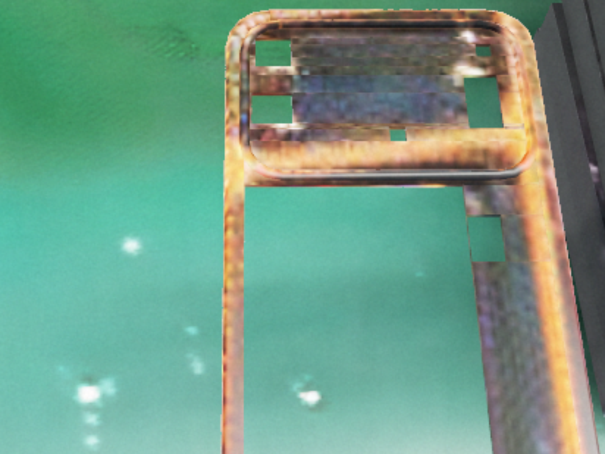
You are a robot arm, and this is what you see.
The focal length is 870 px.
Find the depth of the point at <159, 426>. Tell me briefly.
38.0 cm or so.
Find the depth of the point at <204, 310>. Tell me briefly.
40.6 cm or so.
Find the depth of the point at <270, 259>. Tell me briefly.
41.9 cm or so.
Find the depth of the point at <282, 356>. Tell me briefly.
39.7 cm or so.
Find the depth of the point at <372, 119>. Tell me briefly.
21.6 cm or so.
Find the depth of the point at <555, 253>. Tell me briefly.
20.2 cm or so.
